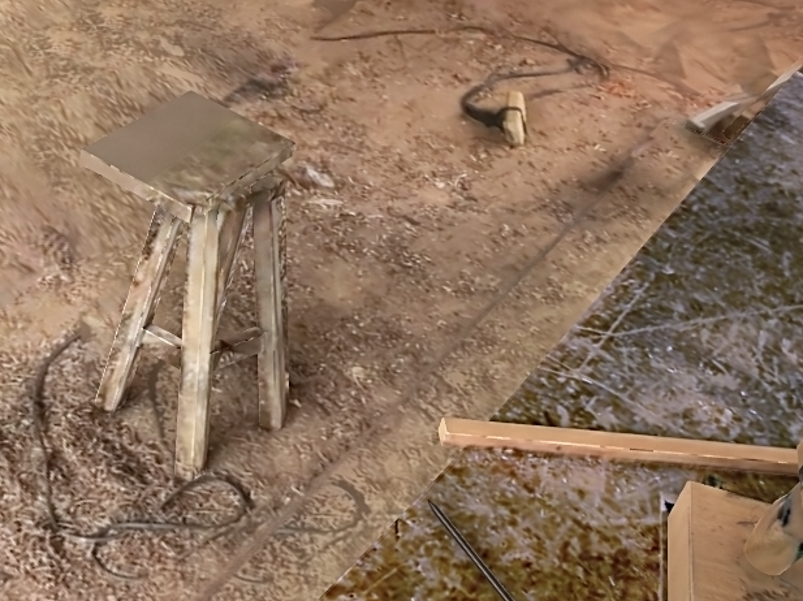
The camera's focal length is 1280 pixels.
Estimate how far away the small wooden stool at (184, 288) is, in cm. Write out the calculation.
True size ~ 59.3 cm
Edges: (181, 478), (188, 91)
Size in the image = sqrt((188 - 181)**2 + (478 - 91)**2) = 387 px
Distance = focal length * true size / size in the image = 1280 * 59.3 / 387 = 196.1 cm
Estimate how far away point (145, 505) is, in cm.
194.0
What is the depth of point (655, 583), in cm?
91.4
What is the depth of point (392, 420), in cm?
216.9
